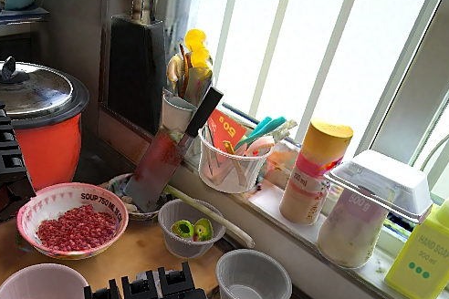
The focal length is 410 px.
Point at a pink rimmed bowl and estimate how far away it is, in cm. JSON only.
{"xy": [40, 209], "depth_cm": 74.3}
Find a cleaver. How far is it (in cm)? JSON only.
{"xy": [170, 146], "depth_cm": 78.3}
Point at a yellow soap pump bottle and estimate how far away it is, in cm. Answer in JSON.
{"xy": [426, 260], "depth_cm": 55.5}
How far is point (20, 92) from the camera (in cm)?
70.9
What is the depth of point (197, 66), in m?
0.80
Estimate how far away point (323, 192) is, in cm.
65.5
